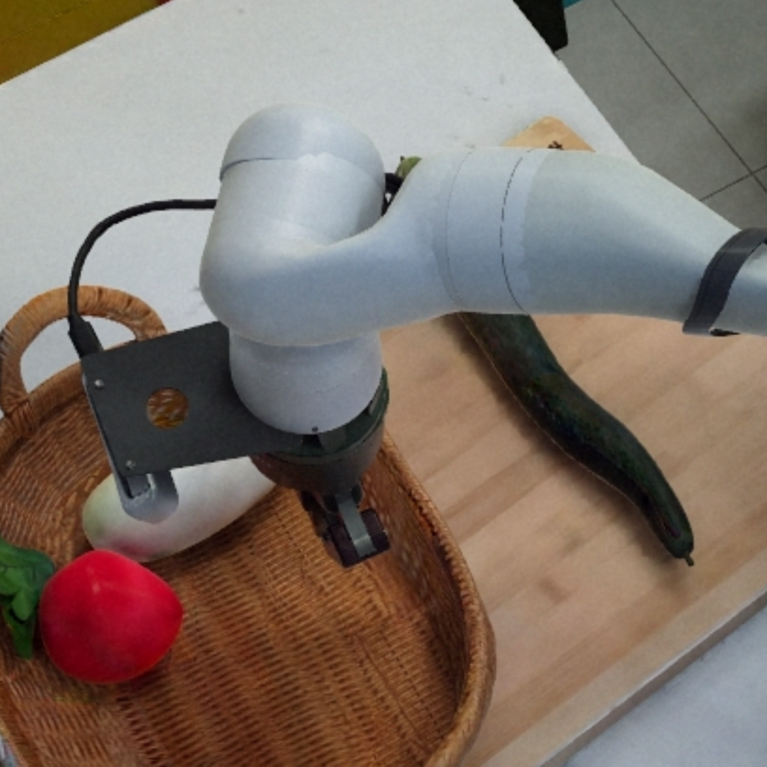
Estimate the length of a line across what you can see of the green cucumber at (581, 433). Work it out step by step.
True size ≈ 3.6 cm
Endpoints: (562, 450), (607, 411)
Size in pixels = √((607 - 562)² + (450 - 411)²) = 60 px
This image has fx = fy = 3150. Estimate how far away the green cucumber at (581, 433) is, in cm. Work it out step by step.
Depth = focal length × true size / size in pixels = 3150 × 3.6 / 60 = 189.0 cm
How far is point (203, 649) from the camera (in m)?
1.84
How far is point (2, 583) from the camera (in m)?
1.81
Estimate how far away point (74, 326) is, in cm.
156.3
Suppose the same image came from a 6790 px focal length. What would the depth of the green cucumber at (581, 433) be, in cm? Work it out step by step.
Depth = focal length × true size / size in pixels = 6790 × 3.6 / 60 = 407.4 cm
